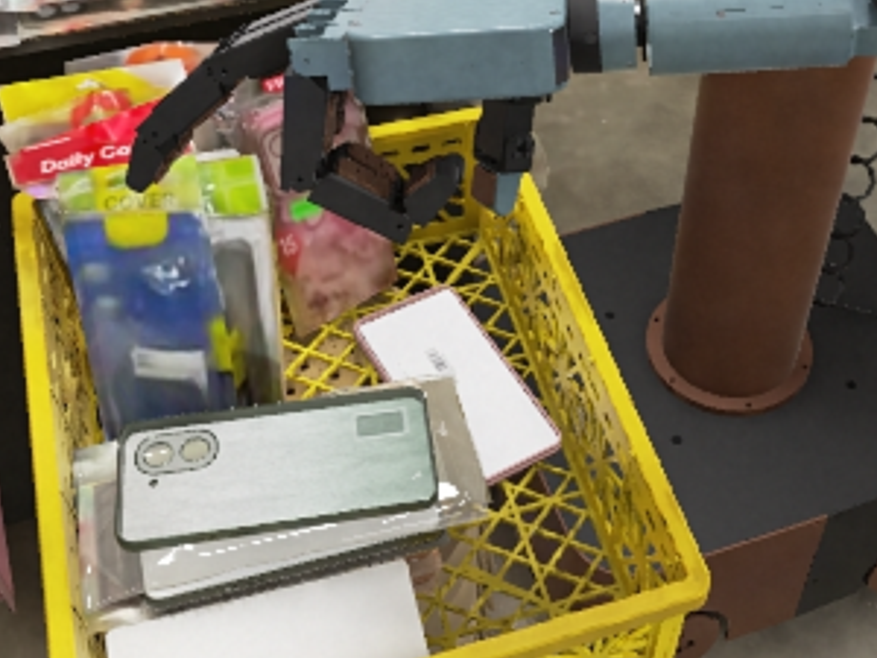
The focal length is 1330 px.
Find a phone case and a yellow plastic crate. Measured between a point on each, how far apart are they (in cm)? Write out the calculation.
Phone case: at (293, 445), depth ≈ 76.1 cm
Yellow plastic crate: at (524, 647), depth ≈ 69.2 cm
Offset across the image ≈ 16.6 cm
Depth offset = 76.1 − 69.2 = 6.9 cm
Straight-line distance = √(offset across the image² + depth offset²) = √(16.6² + 6.9²) = 18.0 cm
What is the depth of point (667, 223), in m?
1.669
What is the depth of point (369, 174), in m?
0.580
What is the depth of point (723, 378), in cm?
145.0
